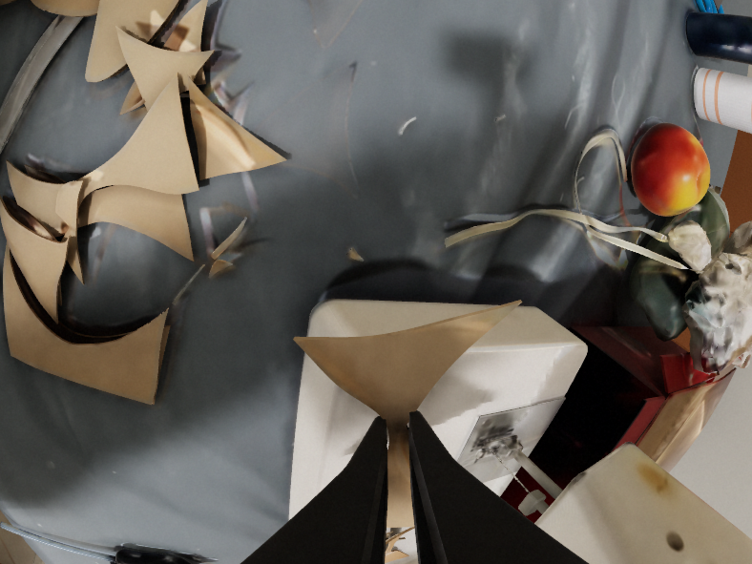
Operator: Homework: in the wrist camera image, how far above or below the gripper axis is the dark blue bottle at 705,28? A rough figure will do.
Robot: 24cm up
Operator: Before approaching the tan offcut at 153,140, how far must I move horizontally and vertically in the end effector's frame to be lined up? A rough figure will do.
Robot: 10cm to the left, 9cm up
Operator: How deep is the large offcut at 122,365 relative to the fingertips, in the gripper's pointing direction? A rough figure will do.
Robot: 4cm
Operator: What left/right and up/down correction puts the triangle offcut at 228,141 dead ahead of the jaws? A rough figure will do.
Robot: 7cm to the left, 9cm up
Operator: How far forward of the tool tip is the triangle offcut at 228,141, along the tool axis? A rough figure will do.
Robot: 7cm
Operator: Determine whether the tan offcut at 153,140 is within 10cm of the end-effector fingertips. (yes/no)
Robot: no
